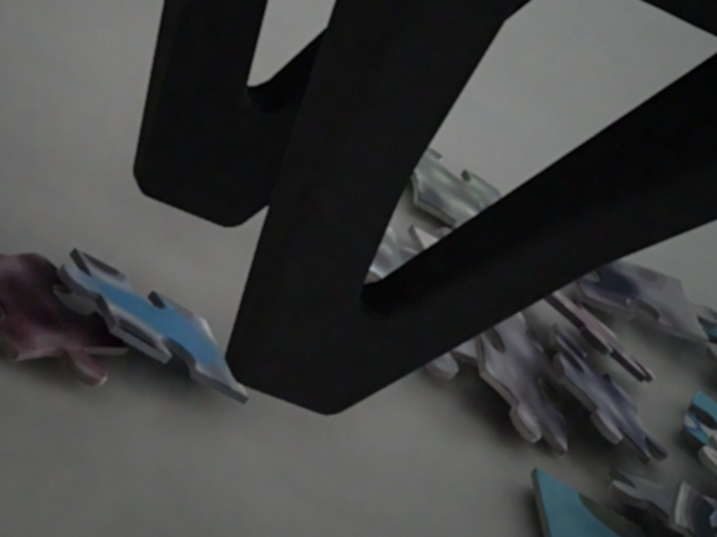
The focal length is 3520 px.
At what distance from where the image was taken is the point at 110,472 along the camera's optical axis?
1.155 ft

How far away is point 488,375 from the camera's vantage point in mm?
419

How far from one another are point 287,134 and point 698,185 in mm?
57

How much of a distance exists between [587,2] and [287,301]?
249 millimetres

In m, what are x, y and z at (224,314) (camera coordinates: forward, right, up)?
(0.400, -0.015, -0.005)

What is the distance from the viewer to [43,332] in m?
0.362

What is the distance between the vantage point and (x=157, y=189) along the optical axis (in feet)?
1.271

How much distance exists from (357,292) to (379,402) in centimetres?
5.3

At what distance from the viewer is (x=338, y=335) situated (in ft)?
1.178

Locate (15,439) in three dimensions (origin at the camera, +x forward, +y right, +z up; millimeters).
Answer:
(345, -34, -17)

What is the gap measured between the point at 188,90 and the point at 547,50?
7.27 inches

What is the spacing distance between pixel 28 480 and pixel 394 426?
0.240 ft

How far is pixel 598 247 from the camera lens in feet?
1.173

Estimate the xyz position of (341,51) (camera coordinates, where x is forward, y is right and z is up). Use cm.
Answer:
(33.7, -0.2, 2.1)

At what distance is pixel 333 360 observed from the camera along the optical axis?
0.362m

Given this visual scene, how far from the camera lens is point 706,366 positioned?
1.590ft

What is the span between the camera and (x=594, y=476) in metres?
0.428

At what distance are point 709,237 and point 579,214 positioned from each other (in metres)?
0.180
